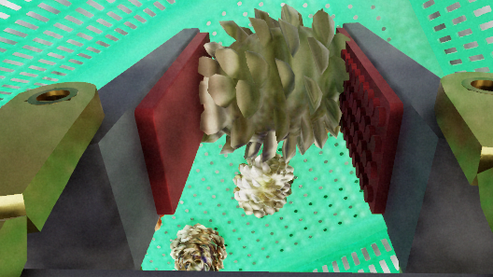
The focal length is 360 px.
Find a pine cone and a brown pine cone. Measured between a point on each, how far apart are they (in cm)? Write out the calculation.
Pine cone: at (302, 97), depth ≈ 8.5 cm
Brown pine cone: at (209, 244), depth ≈ 24.5 cm
Gap in the image plane ≈ 8.7 cm
Depth gap = 24.5 − 8.5 = 16.0 cm
Distance = √(gap in the image plane² + depth gap²) = √(8.7² + 16.0²) = 18.2 cm
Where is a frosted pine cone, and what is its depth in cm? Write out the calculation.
Pixel: (272, 175)
Edge pixels: (234, 197), (293, 173)
Span in the image = √((293 − 234)² + (197 − 173)²) = 64 px
Real span ≈ 4.1 cm
Distance from the camera = focal length × real span ÷ span in the image = 360 × 4.1 ÷ 64 = 23.1 cm
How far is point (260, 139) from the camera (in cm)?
9.4
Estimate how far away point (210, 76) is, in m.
0.09
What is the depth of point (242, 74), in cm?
8.5
